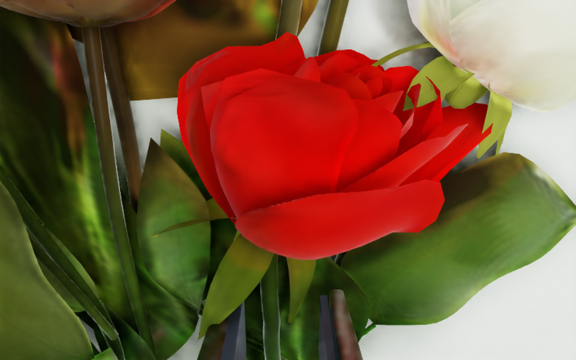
Give the vertical distance between the gripper's pointing direction and the point at (462, 322) in the hand-mounted camera view.
[A] up by 2.2 centimeters [B] down by 2.2 centimeters
B
Along the viewing direction, how far away is the point at (551, 86)?
[A] 2.7 centimeters [B] 5.6 centimeters [C] 11.8 centimeters [D] 24.7 centimeters
C
Relative to the hand, does the point at (462, 322) fall on the left or right?
[A] left [B] right
B
What two moves in the plane normal to the approach direction would put the TCP in line with the point at (451, 181)?
[A] right by 4.9 centimeters / down by 4.0 centimeters [B] left by 4.9 centimeters / up by 4.0 centimeters [C] right by 4.9 centimeters / up by 4.0 centimeters [D] left by 4.9 centimeters / down by 4.0 centimeters
C
